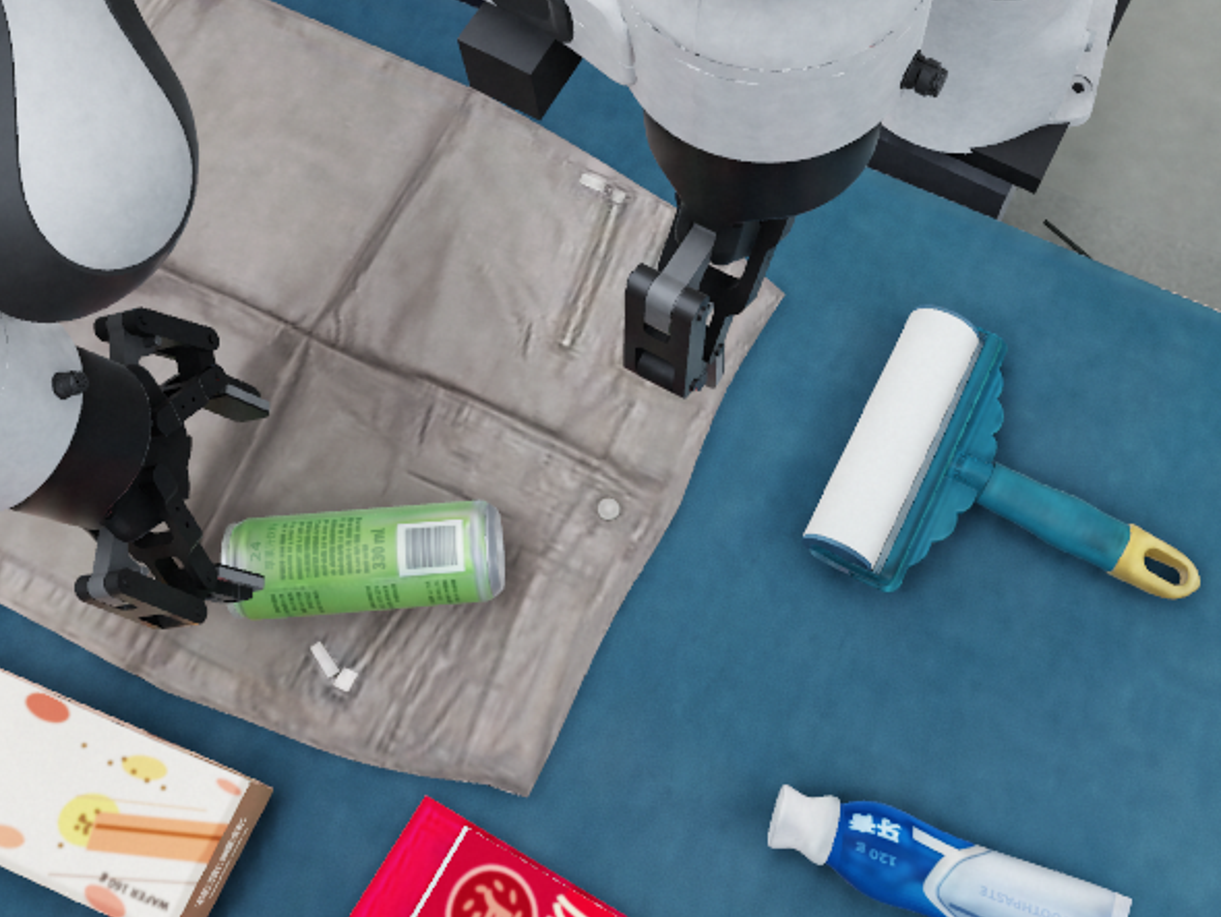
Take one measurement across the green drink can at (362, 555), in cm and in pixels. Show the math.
True size ~ 5.6 cm
Edge pixels: (359, 509), (367, 610)
Size in the image = sqrt((367 - 359)**2 + (610 - 509)**2) = 101 px
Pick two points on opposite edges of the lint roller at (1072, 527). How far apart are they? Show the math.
True size ~ 21.3 cm
Edge pixels: (858, 423), (1197, 588)
Size in the image = sqrt((1197 - 858)**2 + (588 - 423)**2) = 377 px
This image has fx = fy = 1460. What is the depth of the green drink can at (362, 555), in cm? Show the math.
Distance from the camera = focal length * true size / size in the image = 1460 * 5.6 / 101 = 81.0 cm
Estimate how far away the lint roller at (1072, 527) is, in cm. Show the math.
Distance from the camera = focal length * true size / size in the image = 1460 * 21.3 / 377 = 82.5 cm
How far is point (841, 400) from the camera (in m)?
0.883
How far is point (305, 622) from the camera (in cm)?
83.3
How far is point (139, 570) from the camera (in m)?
0.649
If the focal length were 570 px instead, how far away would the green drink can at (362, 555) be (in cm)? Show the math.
Distance from the camera = focal length * true size / size in the image = 570 * 5.6 / 101 = 31.6 cm
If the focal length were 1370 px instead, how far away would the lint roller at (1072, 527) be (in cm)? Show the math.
Distance from the camera = focal length * true size / size in the image = 1370 * 21.3 / 377 = 77.4 cm
